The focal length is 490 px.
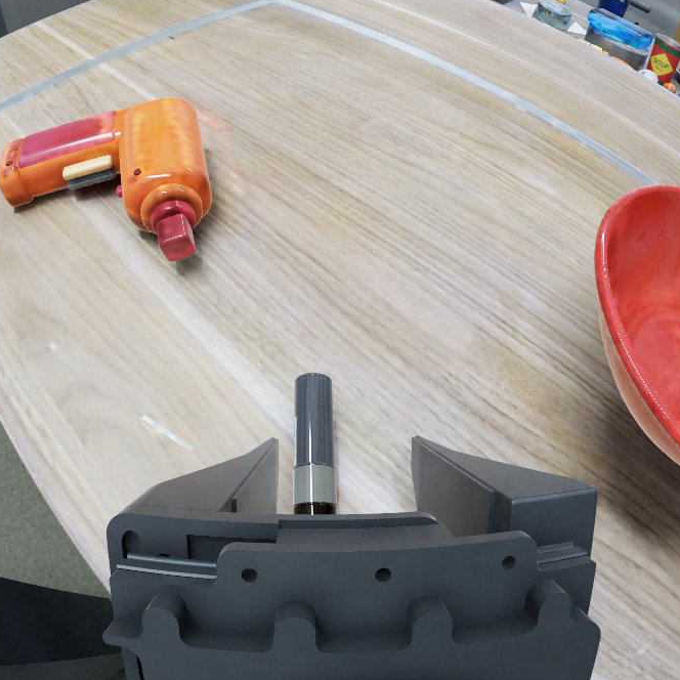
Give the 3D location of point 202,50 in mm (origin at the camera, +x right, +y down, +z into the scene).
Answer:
(-133, -279, 407)

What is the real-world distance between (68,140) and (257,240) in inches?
5.67

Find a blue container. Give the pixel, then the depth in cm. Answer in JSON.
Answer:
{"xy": [638, 35], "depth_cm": 68.8}

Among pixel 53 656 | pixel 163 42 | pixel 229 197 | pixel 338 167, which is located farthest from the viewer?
pixel 53 656

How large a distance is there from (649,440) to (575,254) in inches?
5.15

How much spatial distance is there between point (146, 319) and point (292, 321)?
7.7cm

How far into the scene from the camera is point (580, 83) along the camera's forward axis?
442mm

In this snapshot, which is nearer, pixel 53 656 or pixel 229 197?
pixel 229 197

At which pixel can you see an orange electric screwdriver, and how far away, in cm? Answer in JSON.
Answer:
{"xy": [160, 174], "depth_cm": 24.1}

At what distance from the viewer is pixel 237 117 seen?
34.5 centimetres

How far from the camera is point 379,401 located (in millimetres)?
232

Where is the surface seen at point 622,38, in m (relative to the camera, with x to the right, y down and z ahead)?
(0.559, -0.563, 0.717)

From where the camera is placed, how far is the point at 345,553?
0.069 m

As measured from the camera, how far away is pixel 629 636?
0.573 ft

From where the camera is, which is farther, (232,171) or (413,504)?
(232,171)

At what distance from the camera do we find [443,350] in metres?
0.250

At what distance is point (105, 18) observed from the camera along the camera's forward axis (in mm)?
456

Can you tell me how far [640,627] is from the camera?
177 millimetres

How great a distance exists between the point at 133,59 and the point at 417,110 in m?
0.279
